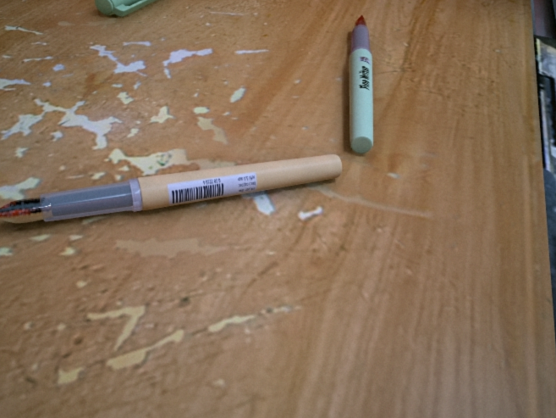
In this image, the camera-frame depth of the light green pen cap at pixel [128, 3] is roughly 12.0 inches.
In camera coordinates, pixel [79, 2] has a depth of 12.3 inches.
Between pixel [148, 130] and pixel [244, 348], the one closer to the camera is pixel [244, 348].
